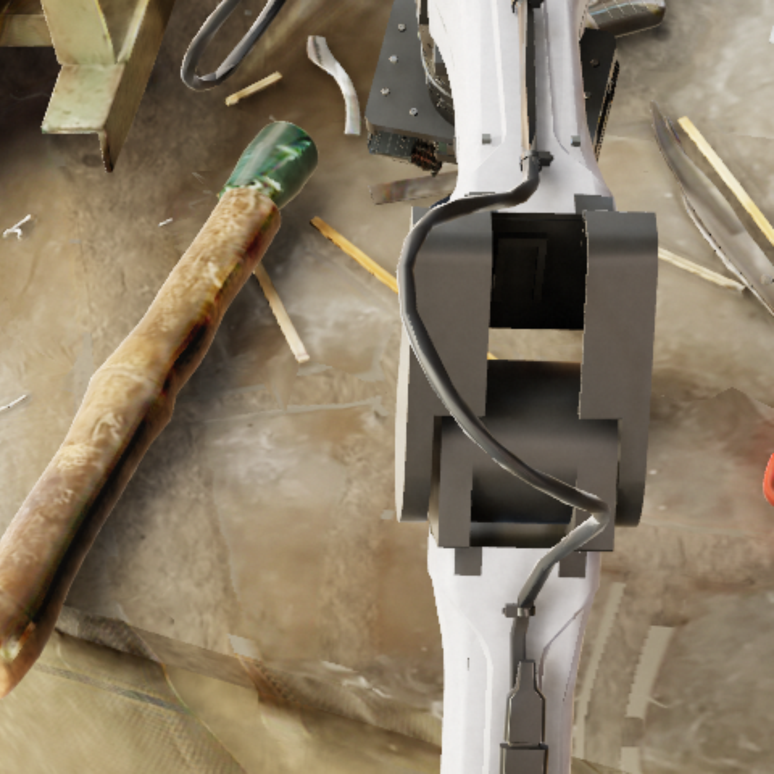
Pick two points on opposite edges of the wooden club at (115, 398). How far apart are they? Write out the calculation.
Actual size ≈ 4.1 cm
Edge pixels: (89, 382), (164, 427)
Size in pixels = √((164 - 89)² + (427 - 382)²) = 87 px
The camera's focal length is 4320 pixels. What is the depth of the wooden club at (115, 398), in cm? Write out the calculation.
Depth = focal length · actual size / size in pixels = 4320 · 4.1 / 87 = 203.6 cm
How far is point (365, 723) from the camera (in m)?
1.984
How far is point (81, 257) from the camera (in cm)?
213.2
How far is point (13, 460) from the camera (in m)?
2.043
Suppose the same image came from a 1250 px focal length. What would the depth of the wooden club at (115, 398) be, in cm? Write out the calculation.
Depth = focal length · actual size / size in pixels = 1250 · 4.1 / 87 = 58.9 cm
